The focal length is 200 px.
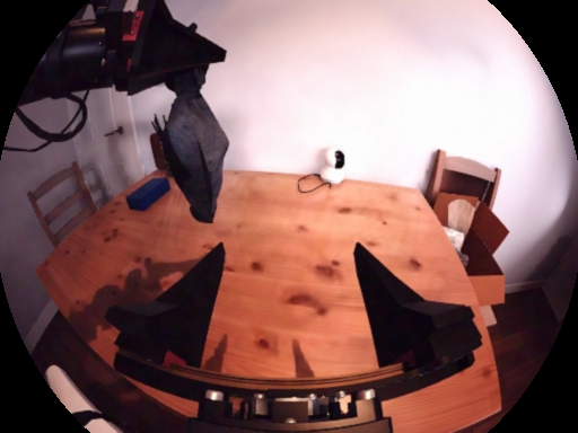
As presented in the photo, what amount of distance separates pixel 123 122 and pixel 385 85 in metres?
1.20

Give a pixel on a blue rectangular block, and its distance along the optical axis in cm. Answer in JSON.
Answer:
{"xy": [150, 193], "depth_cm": 54.6}

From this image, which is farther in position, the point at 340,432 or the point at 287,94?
the point at 287,94

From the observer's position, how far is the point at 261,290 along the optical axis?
32.4cm

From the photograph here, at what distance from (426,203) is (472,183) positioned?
332 millimetres

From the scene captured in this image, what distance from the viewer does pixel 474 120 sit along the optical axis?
0.47 metres

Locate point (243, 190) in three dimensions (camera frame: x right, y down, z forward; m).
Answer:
(-0.145, -0.084, 0.628)

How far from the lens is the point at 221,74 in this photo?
583mm

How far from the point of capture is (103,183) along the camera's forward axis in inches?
39.33

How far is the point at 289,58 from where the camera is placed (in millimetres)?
523

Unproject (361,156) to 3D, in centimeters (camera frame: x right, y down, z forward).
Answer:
(26.1, -21.6, 67.3)

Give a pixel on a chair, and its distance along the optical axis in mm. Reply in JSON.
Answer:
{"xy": [463, 164], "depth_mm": 562}

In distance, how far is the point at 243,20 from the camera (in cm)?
45.3

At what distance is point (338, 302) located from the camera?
30.3cm

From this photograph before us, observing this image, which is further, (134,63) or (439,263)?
(439,263)

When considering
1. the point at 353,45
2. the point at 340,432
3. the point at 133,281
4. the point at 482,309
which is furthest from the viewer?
the point at 482,309

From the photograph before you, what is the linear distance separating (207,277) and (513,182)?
3.962 feet

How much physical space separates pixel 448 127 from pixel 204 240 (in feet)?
2.83

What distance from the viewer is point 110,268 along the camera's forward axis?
0.33 meters
